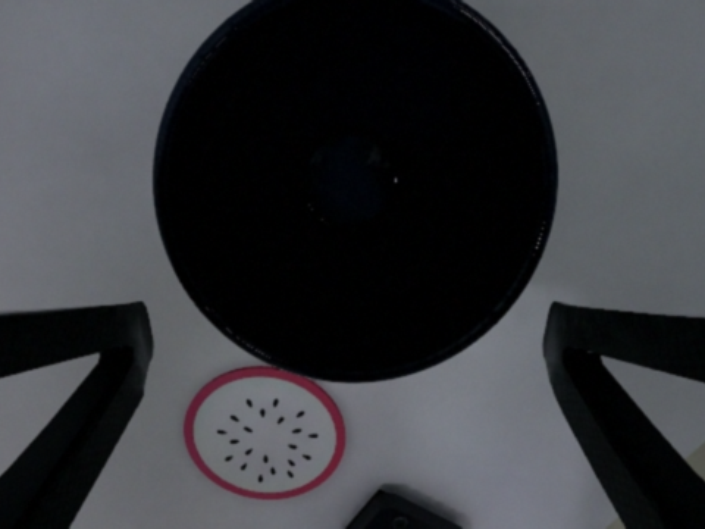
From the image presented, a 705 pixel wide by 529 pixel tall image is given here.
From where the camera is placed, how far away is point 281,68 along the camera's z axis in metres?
0.088

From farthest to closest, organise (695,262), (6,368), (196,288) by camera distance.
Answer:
(695,262) > (196,288) > (6,368)

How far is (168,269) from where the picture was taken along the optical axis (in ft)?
0.603

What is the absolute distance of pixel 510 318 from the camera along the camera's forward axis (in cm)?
19.7

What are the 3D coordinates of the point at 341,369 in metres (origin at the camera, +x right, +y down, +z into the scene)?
(-0.003, 0.027, 0.089)

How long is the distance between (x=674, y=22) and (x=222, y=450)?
31.7cm

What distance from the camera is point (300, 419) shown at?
0.210 m

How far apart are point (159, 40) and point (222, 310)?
0.460 ft

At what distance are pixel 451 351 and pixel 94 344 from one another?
7.6 centimetres

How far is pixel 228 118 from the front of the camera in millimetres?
89

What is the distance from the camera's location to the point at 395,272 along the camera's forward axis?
0.129 meters

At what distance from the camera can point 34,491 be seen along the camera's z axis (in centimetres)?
5.5

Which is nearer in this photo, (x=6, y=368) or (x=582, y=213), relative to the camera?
(x=6, y=368)

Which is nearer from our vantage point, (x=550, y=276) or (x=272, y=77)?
(x=272, y=77)

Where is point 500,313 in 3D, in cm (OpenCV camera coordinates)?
(3.5, 1.2, 8.4)

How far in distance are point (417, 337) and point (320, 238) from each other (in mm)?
76

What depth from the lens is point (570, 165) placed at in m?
0.173

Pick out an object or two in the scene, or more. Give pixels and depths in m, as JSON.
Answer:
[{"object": "dark navy mug", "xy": [417, 191], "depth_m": 0.146}, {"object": "white coaster", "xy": [231, 425], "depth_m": 0.210}]
